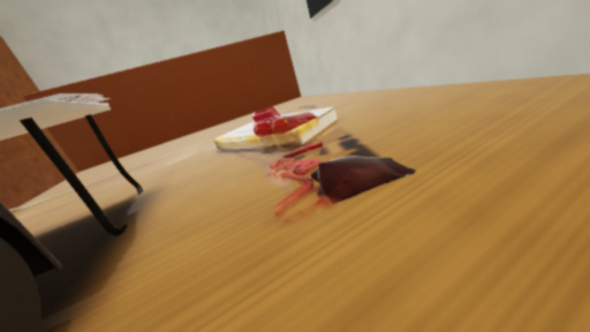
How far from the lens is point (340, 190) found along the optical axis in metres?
0.31

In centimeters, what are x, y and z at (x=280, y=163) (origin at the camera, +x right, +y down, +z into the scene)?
(-3.4, -0.7, 50.4)

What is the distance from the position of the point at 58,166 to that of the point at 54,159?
0.47 inches

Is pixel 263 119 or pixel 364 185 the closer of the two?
pixel 364 185

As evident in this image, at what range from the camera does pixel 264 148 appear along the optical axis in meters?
0.67

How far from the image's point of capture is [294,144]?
58.7 cm

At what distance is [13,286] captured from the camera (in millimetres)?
201

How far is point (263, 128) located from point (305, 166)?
240mm

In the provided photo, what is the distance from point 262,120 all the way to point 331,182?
512 mm

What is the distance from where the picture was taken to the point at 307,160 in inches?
17.95

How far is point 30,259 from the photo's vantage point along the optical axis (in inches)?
9.59

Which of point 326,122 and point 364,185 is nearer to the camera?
point 364,185

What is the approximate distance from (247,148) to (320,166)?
428mm

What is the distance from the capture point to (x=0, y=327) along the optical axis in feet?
0.59

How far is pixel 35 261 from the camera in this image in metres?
0.24

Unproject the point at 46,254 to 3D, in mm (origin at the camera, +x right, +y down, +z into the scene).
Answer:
(-276, 98, 239)

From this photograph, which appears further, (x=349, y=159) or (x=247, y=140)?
(x=247, y=140)

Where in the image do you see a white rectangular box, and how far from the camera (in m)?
(312,127), 0.633 m
